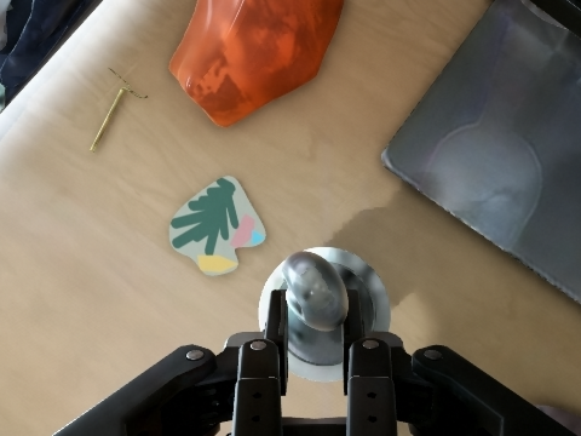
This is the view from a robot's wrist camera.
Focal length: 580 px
Does the gap between the lens and the surface at column 133, row 394 exceed 80 mm?
Yep

Answer this for the image: the surface at column 513, row 178 closer to the camera than the surface at column 372, row 287?
Nope

Compute the depth of the surface at column 421, row 383 in camera coordinates. I need it in millimeters.
Maybe 168 mm.

Can you tell how far the surface at column 305, row 11 is from the camera in millimeters?
Maybe 444 mm.

How far is the surface at column 228, row 101 from where the picture was taken in millimeters?
Approximately 438 mm.

